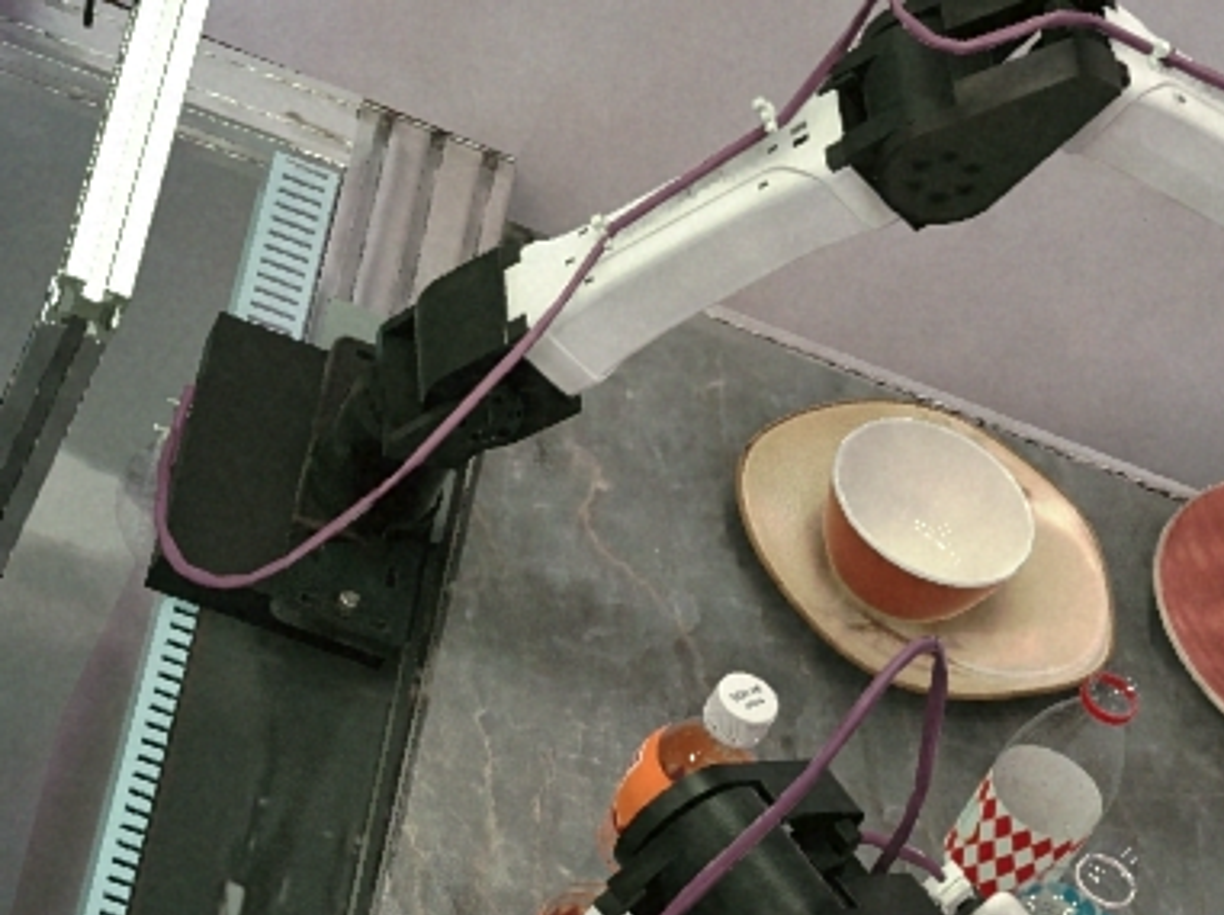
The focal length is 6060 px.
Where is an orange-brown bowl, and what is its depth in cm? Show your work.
Pixel: (897, 518)
Edge pixels: (841, 443), (992, 593)
Apparent size = sqrt((992 - 841)^2 + (593 - 443)^2) = 213 px
Actual size: about 11.1 cm
Distance from the camera = focal length * actual size / apparent size = 6060 * 11.1 / 213 = 315.8 cm
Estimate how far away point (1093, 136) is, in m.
2.836
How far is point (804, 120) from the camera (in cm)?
286.7
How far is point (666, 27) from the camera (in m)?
3.200
